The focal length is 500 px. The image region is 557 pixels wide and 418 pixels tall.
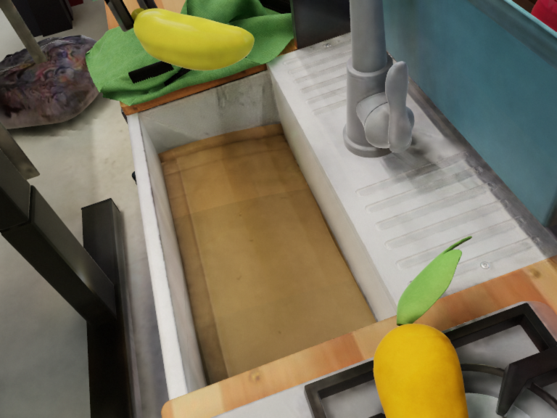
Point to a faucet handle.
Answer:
(393, 126)

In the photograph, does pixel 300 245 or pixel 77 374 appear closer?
pixel 300 245

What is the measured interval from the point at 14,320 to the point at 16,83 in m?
0.725

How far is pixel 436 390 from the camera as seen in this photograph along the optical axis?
220 mm

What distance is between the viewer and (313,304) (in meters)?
0.438

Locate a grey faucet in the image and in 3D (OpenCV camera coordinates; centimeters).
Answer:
(365, 59), at (6.2, -10.7, 35.6)

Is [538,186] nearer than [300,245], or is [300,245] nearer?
[538,186]

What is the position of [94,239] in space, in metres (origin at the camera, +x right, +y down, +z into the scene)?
(-0.416, 0.070, 1.122)

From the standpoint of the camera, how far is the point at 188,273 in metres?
0.468

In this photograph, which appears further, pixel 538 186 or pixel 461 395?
pixel 538 186

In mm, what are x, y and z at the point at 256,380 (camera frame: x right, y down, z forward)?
(-14, 106, 307)

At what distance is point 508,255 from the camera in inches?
13.15

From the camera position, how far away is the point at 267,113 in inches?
22.88

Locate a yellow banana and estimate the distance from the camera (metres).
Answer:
[188,49], 0.322 metres

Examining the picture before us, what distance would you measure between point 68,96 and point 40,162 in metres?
0.205

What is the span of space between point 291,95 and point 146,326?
2.275 feet

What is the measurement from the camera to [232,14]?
53.4 centimetres

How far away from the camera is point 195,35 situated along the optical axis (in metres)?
0.318

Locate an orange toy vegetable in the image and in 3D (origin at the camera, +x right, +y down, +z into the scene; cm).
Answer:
[435,376], at (7.1, 7.6, 22.3)

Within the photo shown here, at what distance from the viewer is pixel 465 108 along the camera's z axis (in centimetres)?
32.1

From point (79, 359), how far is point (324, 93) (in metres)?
0.792
